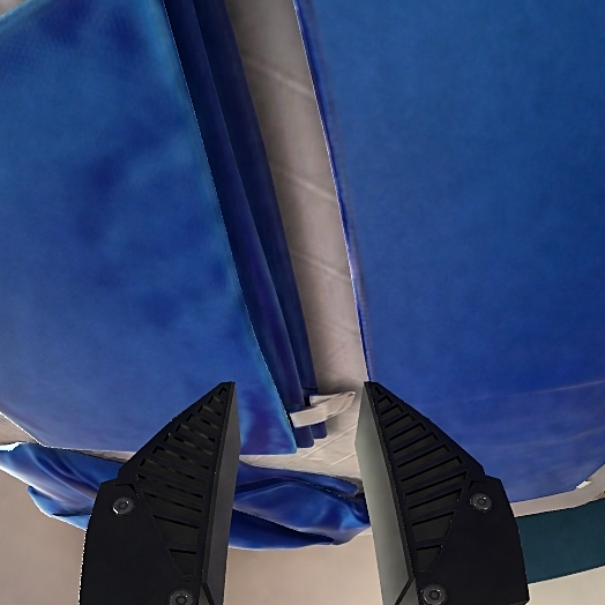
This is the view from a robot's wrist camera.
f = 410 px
The surface at (10, 120) is how far from the camera, in centimetres? Round it. Spell it out.
Twelve centimetres.
Of the surface at (527, 308) and the surface at (567, 243), which has the smaller depth?
The surface at (567, 243).
Which one is more in the foreground, the surface at (8, 245) or the surface at (275, 365)?
The surface at (8, 245).
Give me the range from the camera to the surface at (318, 169). Use centimetres. Round it. Spell it out.
Sixteen centimetres.
What is the distance between the camera and the surface at (75, 311), in centimetres? Round it. Spell it out.
Twenty centimetres.
How far is it from the surface at (10, 120) over to the surface at (527, 308), in centimetres? Round it. Spell it out.
Twenty-seven centimetres.
